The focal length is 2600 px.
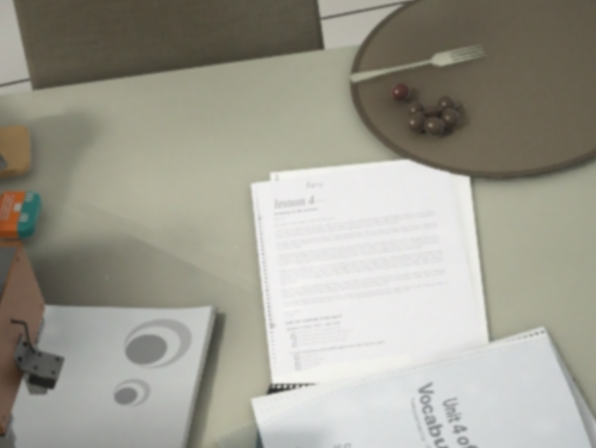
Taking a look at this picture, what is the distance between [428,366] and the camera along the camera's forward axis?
8.344 ft

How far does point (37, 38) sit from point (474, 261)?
0.589 metres

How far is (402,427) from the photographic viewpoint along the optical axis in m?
2.475

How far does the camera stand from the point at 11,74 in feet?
13.602

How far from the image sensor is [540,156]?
275.1 cm

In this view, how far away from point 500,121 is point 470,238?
0.181 metres

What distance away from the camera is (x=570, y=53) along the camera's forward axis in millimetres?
2867

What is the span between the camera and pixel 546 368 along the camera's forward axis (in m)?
2.516

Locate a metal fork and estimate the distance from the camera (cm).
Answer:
[360,77], 286.9 cm

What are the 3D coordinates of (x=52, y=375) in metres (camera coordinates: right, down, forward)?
(-0.215, 0.133, 2.282)

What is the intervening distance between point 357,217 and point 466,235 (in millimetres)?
118

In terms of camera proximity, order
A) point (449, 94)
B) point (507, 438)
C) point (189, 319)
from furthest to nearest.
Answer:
1. point (449, 94)
2. point (189, 319)
3. point (507, 438)

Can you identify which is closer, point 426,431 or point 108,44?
point 426,431

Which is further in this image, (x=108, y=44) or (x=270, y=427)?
(x=108, y=44)

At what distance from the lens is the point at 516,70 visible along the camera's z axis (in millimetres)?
2855

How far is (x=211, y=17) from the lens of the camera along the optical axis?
2.921 m

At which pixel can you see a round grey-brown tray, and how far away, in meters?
(579,74), 2.839 meters

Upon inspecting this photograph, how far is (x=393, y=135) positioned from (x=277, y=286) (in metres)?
0.252

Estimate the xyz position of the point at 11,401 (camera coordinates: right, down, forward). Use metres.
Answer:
(-0.249, 0.154, 2.263)
